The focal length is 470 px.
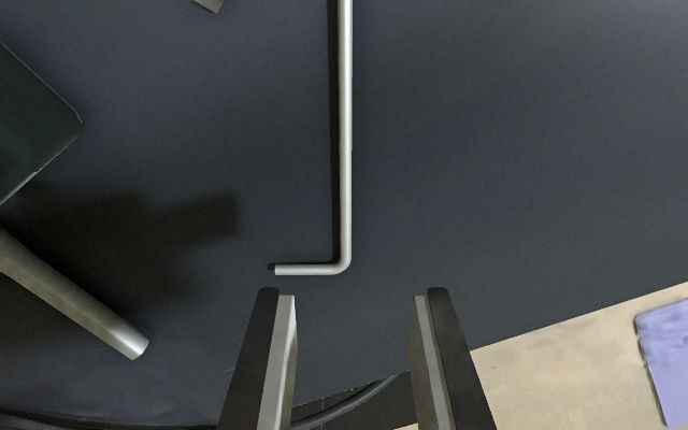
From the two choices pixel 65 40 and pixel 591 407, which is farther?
pixel 591 407

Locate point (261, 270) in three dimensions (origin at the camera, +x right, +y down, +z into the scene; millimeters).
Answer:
(-34, 23, 192)

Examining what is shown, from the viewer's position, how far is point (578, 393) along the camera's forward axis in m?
1.638

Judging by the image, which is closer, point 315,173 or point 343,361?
point 315,173

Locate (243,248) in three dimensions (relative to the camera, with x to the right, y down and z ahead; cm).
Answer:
(-4.0, 1.3, 18.6)

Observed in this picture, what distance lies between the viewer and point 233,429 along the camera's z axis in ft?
0.240

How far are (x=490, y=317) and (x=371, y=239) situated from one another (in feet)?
0.224

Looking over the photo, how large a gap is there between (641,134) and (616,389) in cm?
180.3

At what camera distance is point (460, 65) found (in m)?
0.147

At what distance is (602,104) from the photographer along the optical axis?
0.153 metres

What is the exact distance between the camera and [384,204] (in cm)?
17.5

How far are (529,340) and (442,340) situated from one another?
61.42 inches

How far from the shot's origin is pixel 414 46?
14.4 cm

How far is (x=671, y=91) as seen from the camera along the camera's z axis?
5.95 inches

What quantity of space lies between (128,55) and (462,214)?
0.125 metres

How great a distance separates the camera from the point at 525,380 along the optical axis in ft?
5.243
